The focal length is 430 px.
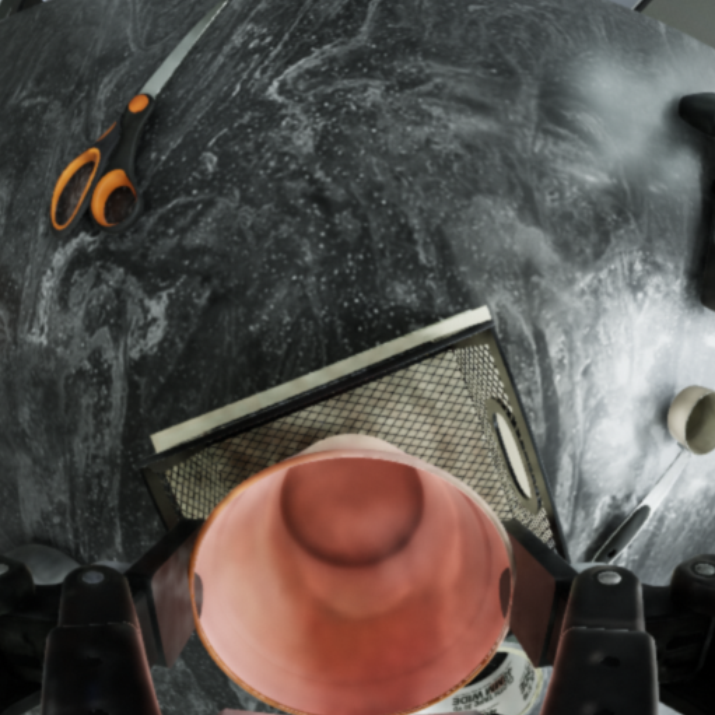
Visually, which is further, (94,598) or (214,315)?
(214,315)

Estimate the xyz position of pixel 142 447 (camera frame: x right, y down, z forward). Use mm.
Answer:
(-128, 54, 229)

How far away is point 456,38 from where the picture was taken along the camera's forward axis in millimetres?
234

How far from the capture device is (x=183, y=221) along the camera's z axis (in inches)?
9.10

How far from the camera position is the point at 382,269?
0.231 meters

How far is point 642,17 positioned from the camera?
0.236 m

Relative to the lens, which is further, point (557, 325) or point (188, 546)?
point (557, 325)

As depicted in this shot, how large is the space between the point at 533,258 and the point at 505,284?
0.025 meters

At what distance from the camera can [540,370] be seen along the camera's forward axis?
231 mm

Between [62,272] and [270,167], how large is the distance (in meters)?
0.153

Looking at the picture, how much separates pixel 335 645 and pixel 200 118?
0.287m

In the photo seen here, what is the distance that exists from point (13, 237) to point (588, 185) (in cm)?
39.9

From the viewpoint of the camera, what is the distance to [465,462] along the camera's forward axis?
17.1 cm

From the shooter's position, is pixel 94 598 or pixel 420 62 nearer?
pixel 94 598

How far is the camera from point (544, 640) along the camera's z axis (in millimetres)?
63

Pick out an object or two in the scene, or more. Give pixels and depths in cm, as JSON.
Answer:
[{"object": "scissors", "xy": [98, 188], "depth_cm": 22.0}, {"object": "measuring scoop", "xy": [697, 423], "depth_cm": 22.6}, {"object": "large pinkish-red cup", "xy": [330, 624], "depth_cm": 12.2}]

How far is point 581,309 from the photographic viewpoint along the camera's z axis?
0.759 feet

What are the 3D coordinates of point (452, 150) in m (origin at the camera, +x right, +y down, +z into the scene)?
(0.058, -0.124, 0.233)
